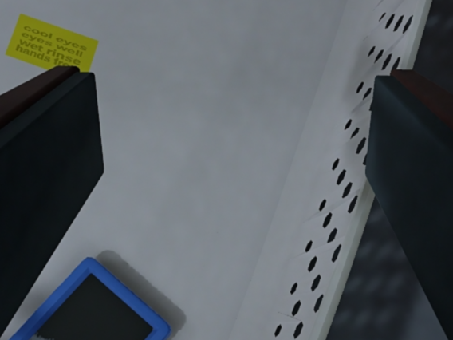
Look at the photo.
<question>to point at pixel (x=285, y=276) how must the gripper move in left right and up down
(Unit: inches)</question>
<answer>right by 0.6, down by 3.0</answer>
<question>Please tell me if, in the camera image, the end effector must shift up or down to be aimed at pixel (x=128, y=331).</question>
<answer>down</answer>
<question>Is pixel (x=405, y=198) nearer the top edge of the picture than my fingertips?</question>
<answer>no</answer>
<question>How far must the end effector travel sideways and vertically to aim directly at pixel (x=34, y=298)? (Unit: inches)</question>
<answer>left by 3.0, down by 3.5</answer>
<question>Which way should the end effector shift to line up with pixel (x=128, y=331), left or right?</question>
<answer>left</answer>
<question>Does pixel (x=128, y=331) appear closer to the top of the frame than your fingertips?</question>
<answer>no</answer>
